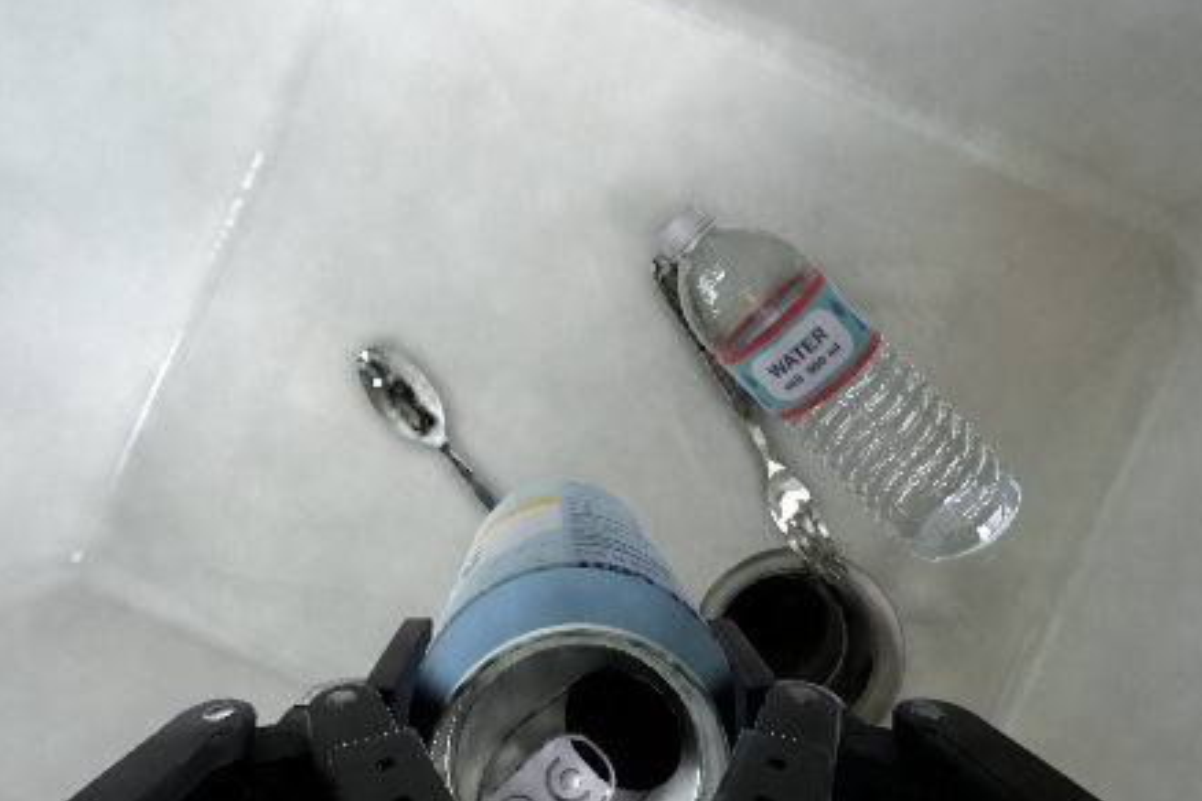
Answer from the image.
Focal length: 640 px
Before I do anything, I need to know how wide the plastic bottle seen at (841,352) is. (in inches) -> 2.2
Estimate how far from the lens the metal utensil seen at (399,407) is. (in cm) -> 32.3
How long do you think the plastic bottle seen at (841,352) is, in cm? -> 18.5
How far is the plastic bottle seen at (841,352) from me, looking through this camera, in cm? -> 27.0
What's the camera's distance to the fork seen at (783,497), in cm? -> 33.1
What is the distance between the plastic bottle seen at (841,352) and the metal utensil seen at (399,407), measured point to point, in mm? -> 209
